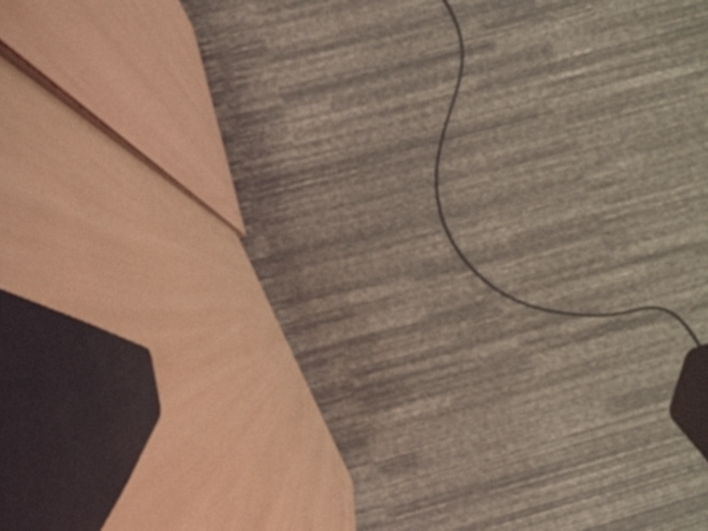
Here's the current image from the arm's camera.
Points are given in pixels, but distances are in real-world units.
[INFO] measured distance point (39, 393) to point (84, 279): 8.3 inches
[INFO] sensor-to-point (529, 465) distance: 34.7 inches
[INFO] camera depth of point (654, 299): 35.9 inches
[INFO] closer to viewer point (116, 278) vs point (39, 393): point (39, 393)
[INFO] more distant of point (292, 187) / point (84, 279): point (292, 187)
